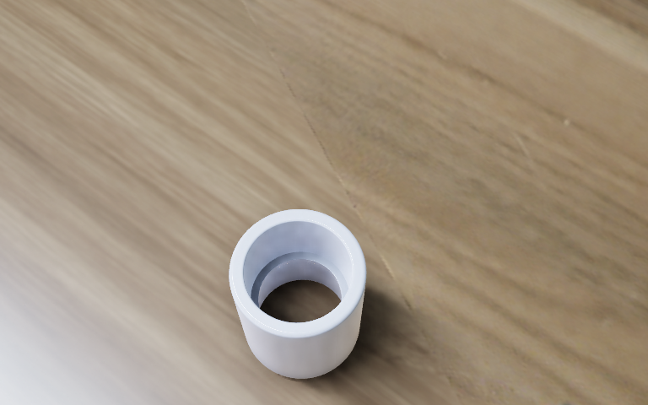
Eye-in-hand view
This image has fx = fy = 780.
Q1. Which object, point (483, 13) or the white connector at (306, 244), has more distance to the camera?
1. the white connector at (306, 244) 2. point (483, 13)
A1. 2. point (483, 13)

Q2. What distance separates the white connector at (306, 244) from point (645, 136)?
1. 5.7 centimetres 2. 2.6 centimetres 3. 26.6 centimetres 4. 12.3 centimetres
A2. 4. 12.3 centimetres

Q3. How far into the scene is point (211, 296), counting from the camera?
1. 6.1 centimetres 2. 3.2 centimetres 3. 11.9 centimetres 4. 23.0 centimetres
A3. 4. 23.0 centimetres

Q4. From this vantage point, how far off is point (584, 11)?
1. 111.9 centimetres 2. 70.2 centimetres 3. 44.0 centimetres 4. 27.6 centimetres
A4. 4. 27.6 centimetres

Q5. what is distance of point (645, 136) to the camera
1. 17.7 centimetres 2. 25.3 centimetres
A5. 2. 25.3 centimetres

